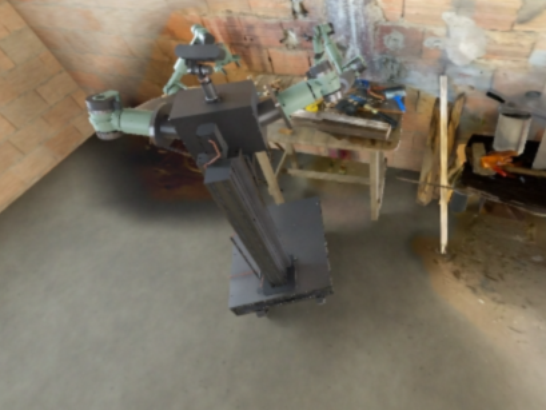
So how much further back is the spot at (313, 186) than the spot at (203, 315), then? Close to 0.34 metres.
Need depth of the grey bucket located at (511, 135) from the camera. Approximately 1.52 metres.
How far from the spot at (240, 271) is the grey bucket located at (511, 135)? I'd say 1.73 metres.
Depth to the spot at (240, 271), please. Looks like 1.92 metres.
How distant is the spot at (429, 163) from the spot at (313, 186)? Close to 0.96 metres.
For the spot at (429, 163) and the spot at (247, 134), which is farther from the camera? I think the spot at (429, 163).
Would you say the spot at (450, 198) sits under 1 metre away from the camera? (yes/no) no
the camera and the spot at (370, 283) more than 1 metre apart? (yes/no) yes
